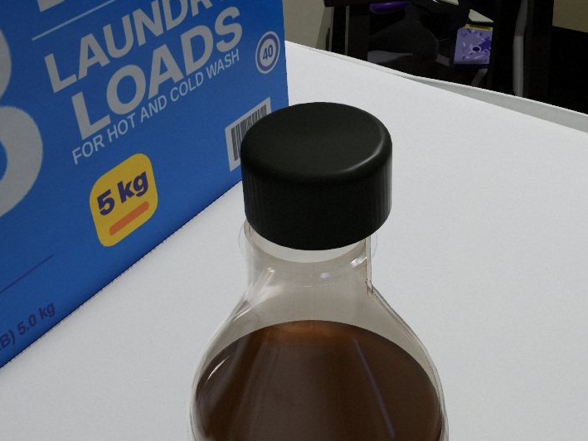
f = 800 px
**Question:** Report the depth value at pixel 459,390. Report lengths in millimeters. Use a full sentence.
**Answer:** The camera is separated from pixel 459,390 by 342 millimetres.

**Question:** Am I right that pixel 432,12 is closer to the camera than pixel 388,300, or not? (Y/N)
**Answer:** N.

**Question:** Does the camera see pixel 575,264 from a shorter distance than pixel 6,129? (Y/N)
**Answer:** N.

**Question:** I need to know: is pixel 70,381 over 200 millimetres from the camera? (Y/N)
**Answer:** Y.

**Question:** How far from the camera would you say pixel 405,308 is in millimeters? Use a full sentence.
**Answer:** The camera sees pixel 405,308 at a depth of 384 millimetres.

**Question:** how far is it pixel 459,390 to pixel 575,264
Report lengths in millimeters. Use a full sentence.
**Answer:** The actual distance between pixel 459,390 and pixel 575,264 is close to 108 millimetres.

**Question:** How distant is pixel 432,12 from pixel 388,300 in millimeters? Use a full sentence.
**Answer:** The straight-line distance between pixel 388,300 and pixel 432,12 is 1672 millimetres.

